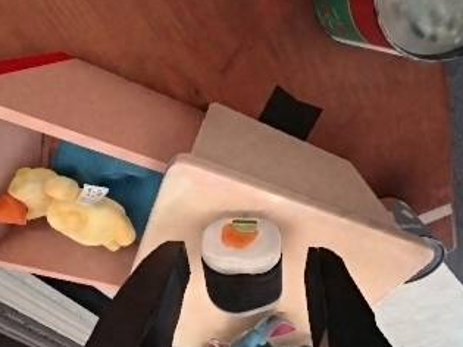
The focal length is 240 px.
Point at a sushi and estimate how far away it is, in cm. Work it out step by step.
Position in the image: (237, 253)
Edges: (241, 217), (241, 315)
Size in pixels = 315 - 217 = 98 px
True size: about 3.9 cm
Depth = focal length * true size / size in pixels = 240 * 3.9 / 98 = 9.6 cm
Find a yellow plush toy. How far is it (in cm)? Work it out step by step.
Position in the image: (93, 224)
Edges: (59, 230), (73, 179)
Size in pixels = sqrt((73 - 59)^2 + (230 - 179)^2) = 53 px
True size: about 3.1 cm
Depth = focal length * true size / size in pixels = 240 * 3.1 / 53 = 14.0 cm
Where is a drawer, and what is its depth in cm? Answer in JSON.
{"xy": [90, 102], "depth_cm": 12.7}
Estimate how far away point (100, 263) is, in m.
0.164
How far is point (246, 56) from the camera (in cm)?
16.8
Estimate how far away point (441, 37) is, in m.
0.095
